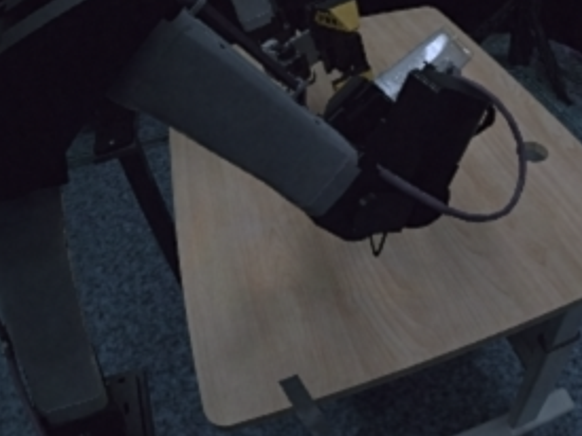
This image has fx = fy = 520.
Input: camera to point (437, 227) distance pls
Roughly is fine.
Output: around 24 inches
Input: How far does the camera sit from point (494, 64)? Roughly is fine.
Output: around 34 inches
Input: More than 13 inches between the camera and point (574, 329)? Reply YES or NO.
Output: YES
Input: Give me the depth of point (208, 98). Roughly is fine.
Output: around 10 inches
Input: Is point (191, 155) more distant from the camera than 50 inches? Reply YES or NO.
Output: NO
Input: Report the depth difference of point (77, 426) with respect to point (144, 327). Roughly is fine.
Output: around -39 inches
